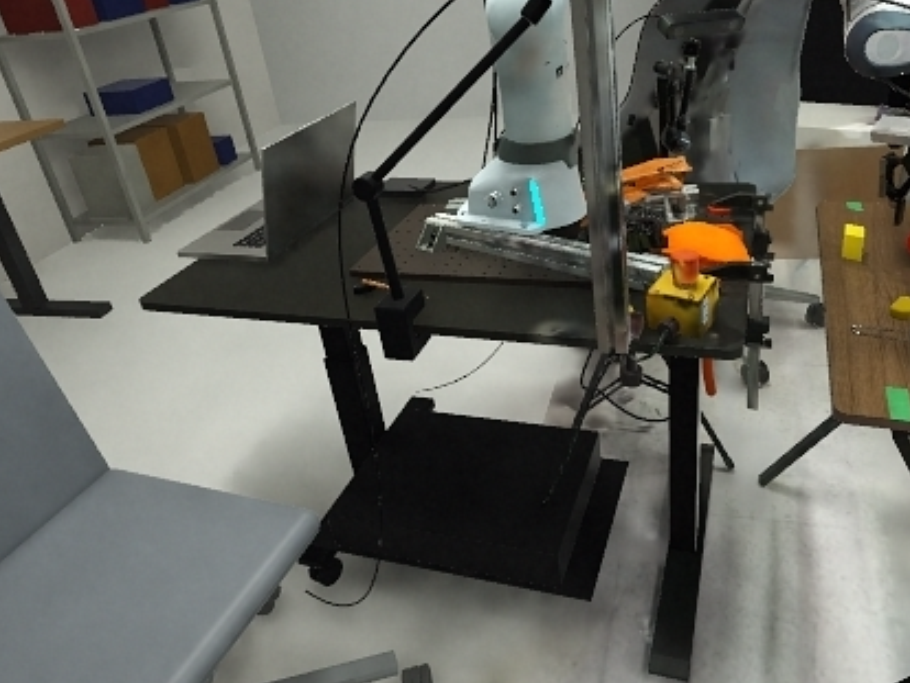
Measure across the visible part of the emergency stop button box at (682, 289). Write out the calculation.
Actual span ≈ 11.4 cm
Edges: (682, 250), (682, 336)
Span in the image = 336 - 250 = 86 px
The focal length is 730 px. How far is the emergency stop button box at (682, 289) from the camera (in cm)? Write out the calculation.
Distance from the camera = focal length * actual span / span in the image = 730 * 11.4 / 86 = 96.8 cm
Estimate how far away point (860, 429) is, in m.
1.822
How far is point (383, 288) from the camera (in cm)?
119.1
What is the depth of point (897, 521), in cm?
155.7
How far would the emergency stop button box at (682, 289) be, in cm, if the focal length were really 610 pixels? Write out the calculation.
Distance from the camera = focal length * actual span / span in the image = 610 * 11.4 / 86 = 80.9 cm
